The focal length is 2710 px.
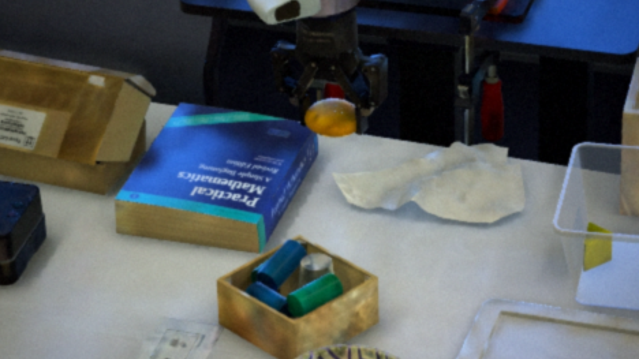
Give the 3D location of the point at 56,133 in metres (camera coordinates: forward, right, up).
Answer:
(3.361, -0.326, 0.058)

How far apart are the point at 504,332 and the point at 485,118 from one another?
1.591 feet

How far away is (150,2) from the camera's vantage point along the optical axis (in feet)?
12.275

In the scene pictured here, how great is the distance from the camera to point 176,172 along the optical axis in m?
3.304

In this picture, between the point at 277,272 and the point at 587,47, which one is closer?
the point at 277,272

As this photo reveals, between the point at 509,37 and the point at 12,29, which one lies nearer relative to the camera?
the point at 509,37

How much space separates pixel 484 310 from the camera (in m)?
3.098

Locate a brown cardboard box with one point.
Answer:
(27, 139)

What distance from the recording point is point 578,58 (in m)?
3.341

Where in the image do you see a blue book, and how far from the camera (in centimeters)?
(201, 172), 330.3 centimeters

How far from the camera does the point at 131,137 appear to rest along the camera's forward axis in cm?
334.2

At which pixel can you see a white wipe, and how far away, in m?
(436,182), 3.315 m

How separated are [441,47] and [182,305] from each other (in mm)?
554

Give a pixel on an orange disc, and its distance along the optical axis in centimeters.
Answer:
(336, 112), 324.6 centimeters

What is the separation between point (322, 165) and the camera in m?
3.404

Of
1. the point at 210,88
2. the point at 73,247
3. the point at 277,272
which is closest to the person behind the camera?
the point at 277,272

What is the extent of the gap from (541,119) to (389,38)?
0.988 m

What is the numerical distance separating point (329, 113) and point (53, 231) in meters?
0.366

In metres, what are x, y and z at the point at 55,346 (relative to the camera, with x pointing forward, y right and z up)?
(3.080, -0.300, -0.189)

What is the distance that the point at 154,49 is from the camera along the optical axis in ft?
12.313

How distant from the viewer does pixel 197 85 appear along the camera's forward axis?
12.241 ft

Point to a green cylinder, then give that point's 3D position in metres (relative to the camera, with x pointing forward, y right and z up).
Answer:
(322, 287), at (3.028, 0.004, -0.121)
